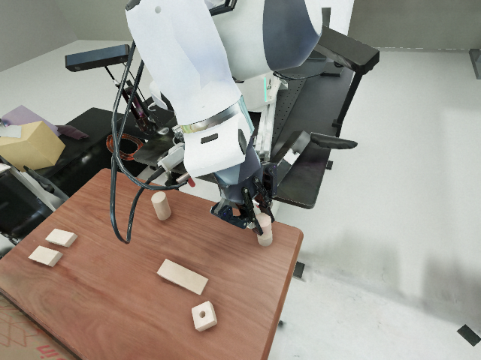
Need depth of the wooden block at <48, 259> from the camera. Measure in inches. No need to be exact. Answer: Roughly 18 inches
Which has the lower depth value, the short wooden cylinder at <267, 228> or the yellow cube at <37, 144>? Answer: The short wooden cylinder
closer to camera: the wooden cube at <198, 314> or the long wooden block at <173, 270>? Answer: The wooden cube
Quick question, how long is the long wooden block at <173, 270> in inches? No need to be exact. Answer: Roughly 4 inches
